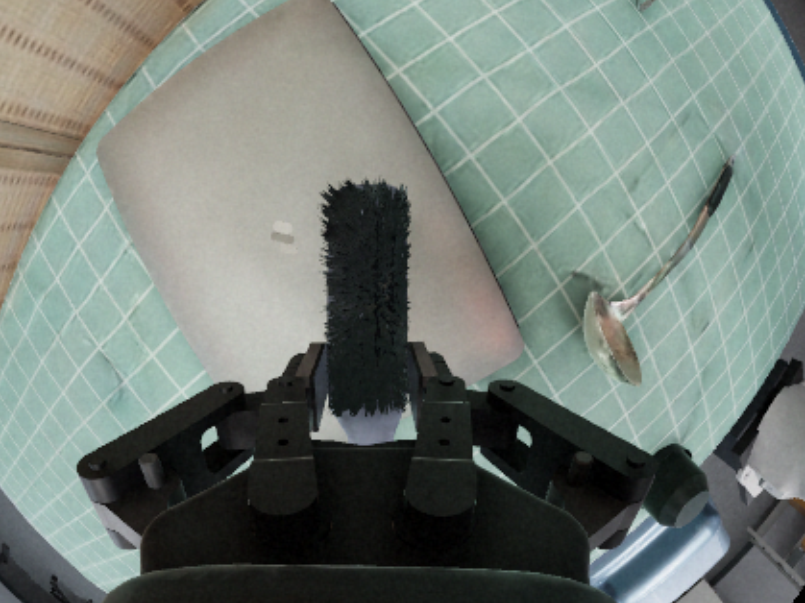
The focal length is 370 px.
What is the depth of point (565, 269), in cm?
24.5
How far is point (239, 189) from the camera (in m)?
0.224
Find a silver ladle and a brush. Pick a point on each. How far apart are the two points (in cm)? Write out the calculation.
Silver ladle: pixel (621, 350), depth ≈ 23.8 cm
Brush: pixel (369, 419), depth ≈ 15.5 cm
Difference across the image ≈ 19.7 cm
Depth difference = 23.8 - 15.5 = 8.3 cm
Distance = sqrt(difference across the image^2 + depth difference^2) = sqrt(19.7^2 + 8.3^2) = 21.4 cm
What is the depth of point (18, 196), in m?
0.283
